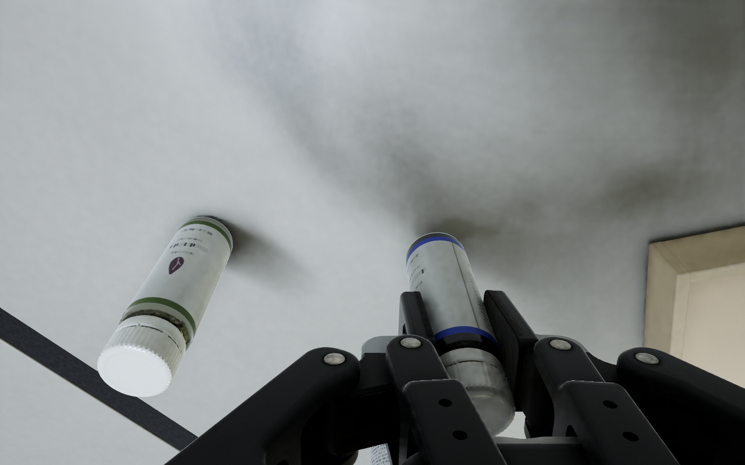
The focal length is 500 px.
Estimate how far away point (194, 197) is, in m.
0.211
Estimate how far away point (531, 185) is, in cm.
20.8
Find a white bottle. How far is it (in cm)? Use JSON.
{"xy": [197, 271], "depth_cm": 18.4}
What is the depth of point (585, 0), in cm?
17.2
